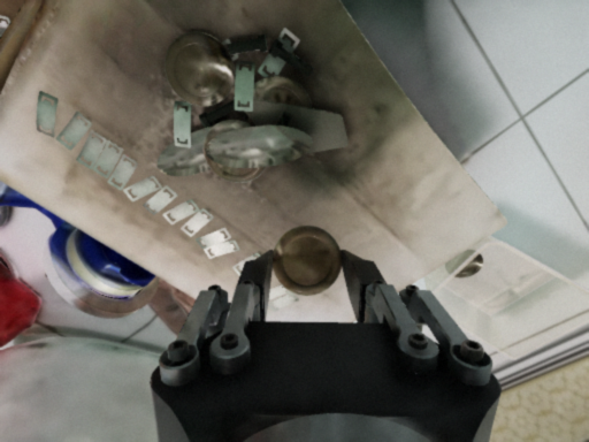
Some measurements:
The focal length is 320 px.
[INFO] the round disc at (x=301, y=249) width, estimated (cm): 4.1
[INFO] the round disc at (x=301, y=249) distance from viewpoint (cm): 19.3
